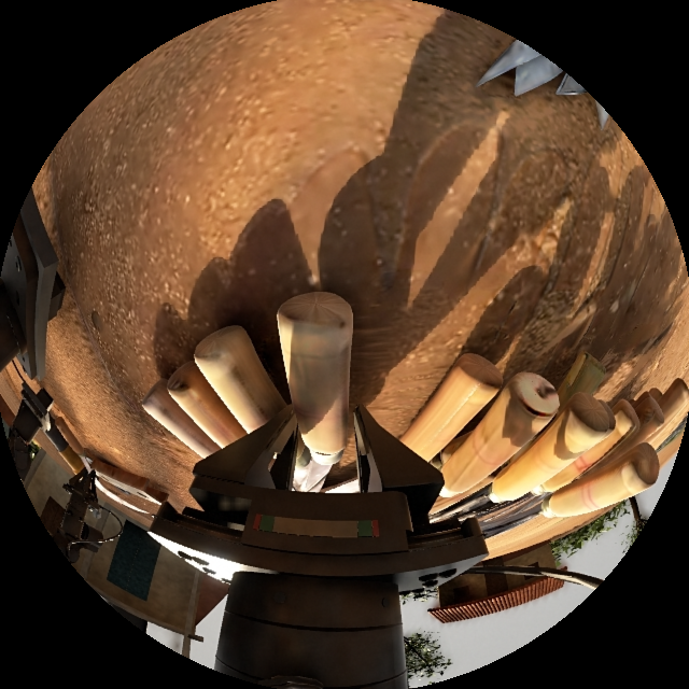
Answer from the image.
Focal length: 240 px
> Which sits in front relative to the camera, the spot at (222, 461) or the spot at (244, 231)?
The spot at (222, 461).
> Estimate the distance from the camera to the sickle located at (321, 349).
92 mm.
> Depth check: which is nearer the camera, the spot at (268, 186) or the spot at (93, 419)?
The spot at (268, 186).
> How far from the camera would you say the spot at (504, 376) is?
141 mm.
> how far away is the spot at (526, 332) from the camera in this shot
119 mm.
> What's the distance from my viewpoint to the spot at (496, 465)?
101 mm.
> Now find how far the sickle located at (321, 349) is from the spot at (93, 419).
452 mm.
> How long would a straight line from the spot at (496, 465) to the spot at (268, 186) be?
175 mm.
